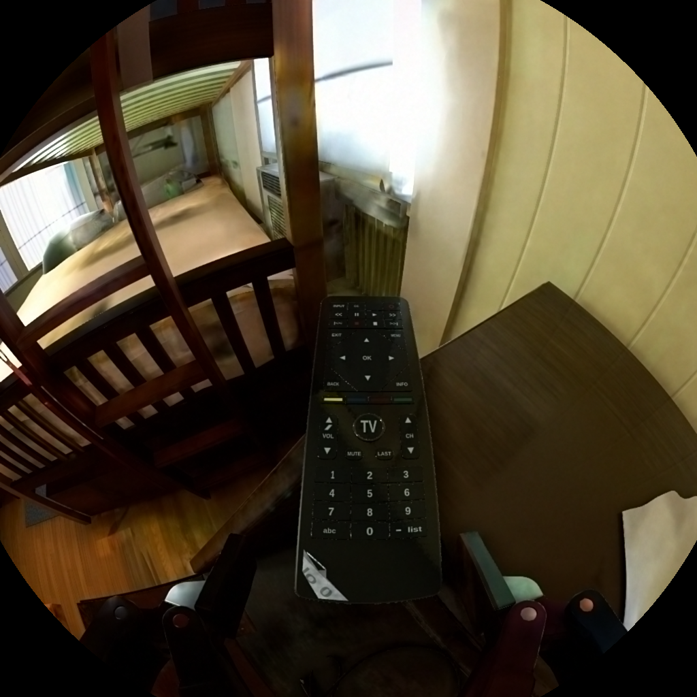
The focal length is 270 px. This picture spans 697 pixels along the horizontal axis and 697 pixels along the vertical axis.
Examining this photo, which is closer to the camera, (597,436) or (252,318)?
(597,436)

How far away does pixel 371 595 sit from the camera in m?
0.066

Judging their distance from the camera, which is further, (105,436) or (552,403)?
(105,436)

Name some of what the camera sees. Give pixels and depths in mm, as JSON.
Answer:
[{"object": "black remote control", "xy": [363, 371], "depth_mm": 129}]

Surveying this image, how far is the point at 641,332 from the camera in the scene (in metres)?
0.164

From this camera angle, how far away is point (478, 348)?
171mm

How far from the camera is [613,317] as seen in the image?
0.628 ft

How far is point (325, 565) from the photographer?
74 millimetres

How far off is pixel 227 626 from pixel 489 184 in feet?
1.360

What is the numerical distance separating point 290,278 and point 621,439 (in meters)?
0.723

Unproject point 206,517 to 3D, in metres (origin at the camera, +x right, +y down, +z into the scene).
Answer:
(-0.632, 0.753, 0.945)

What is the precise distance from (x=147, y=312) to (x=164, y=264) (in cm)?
15.3

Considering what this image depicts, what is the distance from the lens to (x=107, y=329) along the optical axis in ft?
1.418

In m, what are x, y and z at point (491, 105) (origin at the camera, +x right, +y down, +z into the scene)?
(0.155, -0.264, 0.184)

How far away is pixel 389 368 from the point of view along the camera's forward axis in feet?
0.427

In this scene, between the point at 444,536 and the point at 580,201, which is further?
the point at 580,201

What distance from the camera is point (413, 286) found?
0.467 meters

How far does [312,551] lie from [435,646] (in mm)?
343
